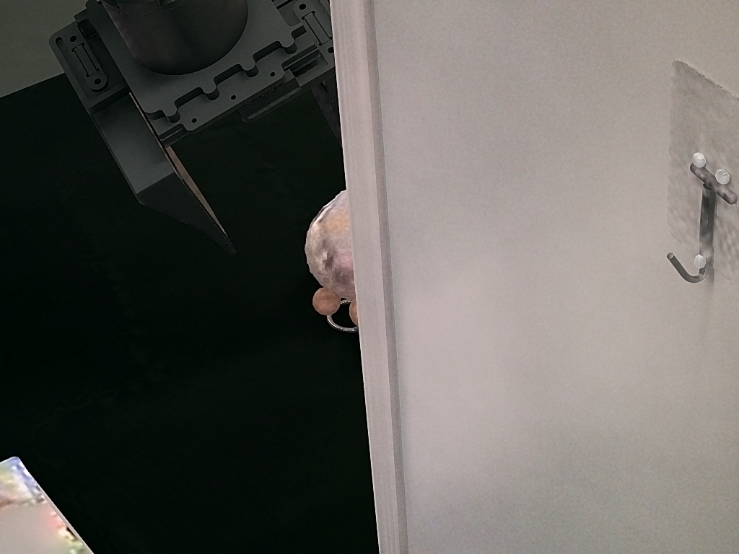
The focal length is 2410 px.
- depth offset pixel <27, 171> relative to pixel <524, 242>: 0.585 m
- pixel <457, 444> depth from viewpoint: 0.887 m
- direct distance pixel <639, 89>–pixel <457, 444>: 0.234 m
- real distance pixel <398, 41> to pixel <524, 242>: 0.081 m
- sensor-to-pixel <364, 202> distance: 0.866 m
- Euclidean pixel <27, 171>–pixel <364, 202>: 0.539 m
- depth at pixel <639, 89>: 0.689 m
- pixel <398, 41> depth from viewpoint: 0.803 m
